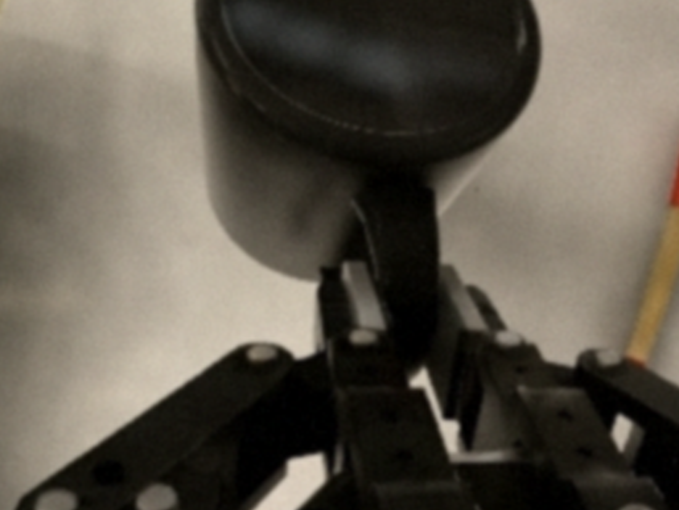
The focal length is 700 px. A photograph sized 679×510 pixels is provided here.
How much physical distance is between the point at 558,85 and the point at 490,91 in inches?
6.73

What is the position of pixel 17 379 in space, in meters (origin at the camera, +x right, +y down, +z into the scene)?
(-0.142, 0.055, 0.284)

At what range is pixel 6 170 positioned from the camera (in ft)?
0.902

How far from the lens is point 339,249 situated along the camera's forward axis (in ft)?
0.645

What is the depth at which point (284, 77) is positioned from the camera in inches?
5.73

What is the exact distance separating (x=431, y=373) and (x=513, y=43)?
80 mm

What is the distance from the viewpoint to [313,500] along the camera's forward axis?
8.9 centimetres

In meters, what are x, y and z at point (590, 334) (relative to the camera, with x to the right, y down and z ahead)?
(0.120, 0.037, 0.319)

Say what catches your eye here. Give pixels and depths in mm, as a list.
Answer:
- black mug (410, 54): 153 mm

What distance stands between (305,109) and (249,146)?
0.069ft

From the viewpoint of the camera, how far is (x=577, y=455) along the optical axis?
92 mm

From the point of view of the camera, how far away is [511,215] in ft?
1.008

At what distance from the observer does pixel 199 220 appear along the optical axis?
0.947 feet

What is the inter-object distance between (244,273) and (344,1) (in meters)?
0.160

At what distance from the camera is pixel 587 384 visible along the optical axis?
123 millimetres
